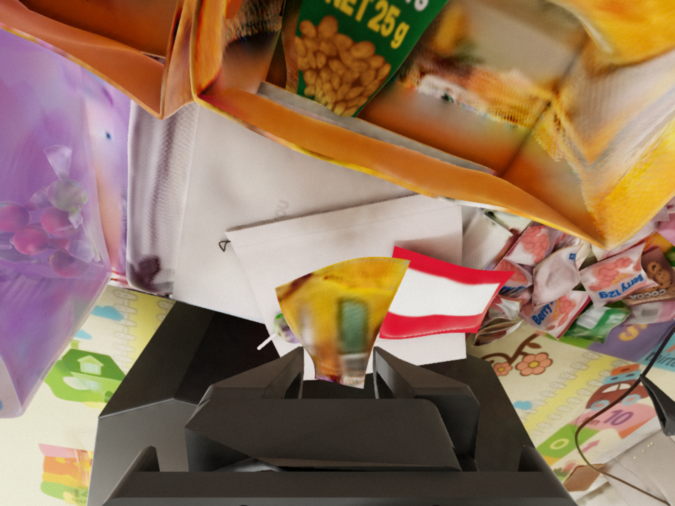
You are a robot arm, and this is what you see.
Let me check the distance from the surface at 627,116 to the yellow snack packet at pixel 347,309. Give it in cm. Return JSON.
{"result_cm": 17.0}
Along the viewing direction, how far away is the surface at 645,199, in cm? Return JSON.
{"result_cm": 12.9}
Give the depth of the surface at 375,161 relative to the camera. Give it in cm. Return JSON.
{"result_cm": 14.7}
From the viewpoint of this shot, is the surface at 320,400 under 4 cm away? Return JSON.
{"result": false}
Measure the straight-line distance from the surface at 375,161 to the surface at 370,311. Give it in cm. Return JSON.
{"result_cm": 7.1}
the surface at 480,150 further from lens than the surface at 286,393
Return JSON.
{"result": true}
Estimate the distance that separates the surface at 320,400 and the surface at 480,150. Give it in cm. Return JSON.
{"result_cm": 19.9}
